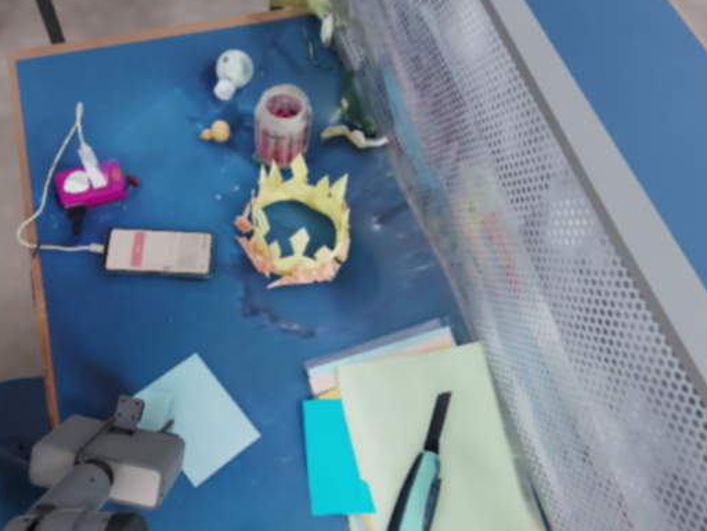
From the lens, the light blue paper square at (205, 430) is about 83.3 centimetres away.
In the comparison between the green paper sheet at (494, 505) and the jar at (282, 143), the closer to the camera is the green paper sheet.
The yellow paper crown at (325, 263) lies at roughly 92.9 centimetres from the camera.
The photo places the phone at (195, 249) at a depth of 95.1 centimetres.
